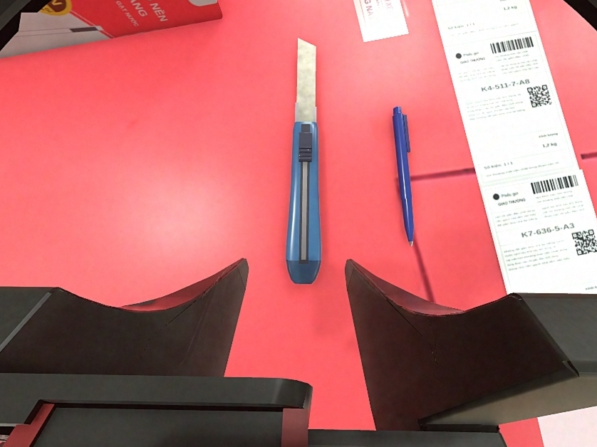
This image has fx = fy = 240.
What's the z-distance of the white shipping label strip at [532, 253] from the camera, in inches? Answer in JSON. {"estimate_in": 8.9}
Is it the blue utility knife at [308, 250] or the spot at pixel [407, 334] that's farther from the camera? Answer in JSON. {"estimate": "blue utility knife at [308, 250]"}
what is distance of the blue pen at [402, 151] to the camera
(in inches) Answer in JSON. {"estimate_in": 8.8}
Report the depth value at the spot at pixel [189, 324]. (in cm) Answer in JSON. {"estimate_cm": 8.1}
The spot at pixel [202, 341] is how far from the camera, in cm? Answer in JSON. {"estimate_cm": 9.2}
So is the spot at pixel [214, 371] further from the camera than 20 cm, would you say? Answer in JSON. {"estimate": false}
